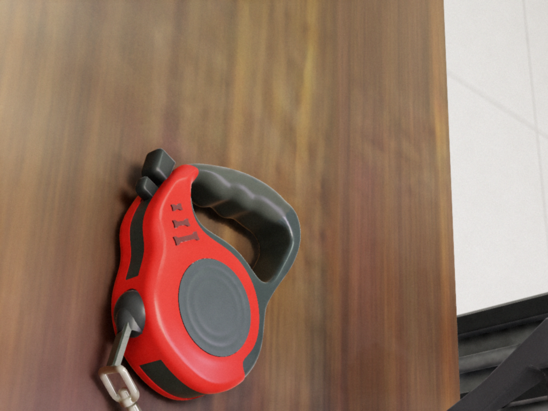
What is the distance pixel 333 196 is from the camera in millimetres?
654

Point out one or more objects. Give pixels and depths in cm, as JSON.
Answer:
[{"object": "red retractable leash", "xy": [173, 294], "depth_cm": 49.0}]

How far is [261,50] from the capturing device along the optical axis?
25.26 inches

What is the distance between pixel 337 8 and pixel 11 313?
33.8 cm

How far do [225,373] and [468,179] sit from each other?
1.823 m

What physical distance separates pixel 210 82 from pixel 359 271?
145mm

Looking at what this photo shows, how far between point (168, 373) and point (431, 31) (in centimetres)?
39.7

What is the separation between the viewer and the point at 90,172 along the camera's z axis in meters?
0.519

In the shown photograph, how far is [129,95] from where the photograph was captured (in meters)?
0.552

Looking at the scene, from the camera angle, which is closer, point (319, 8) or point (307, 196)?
point (307, 196)

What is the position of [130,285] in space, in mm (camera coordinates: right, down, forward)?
(-64, 36, 494)

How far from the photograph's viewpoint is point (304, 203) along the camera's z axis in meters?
0.632

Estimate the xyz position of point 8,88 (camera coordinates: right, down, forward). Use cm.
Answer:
(-11.9, -5.3, 49.6)

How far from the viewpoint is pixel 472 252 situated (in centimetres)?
220.3

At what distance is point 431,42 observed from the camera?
2.595ft

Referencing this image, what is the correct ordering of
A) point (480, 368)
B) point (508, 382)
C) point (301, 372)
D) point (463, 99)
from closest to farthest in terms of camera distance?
point (508, 382) < point (301, 372) < point (480, 368) < point (463, 99)

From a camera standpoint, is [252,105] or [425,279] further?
[425,279]

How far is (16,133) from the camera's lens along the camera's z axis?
0.493 meters
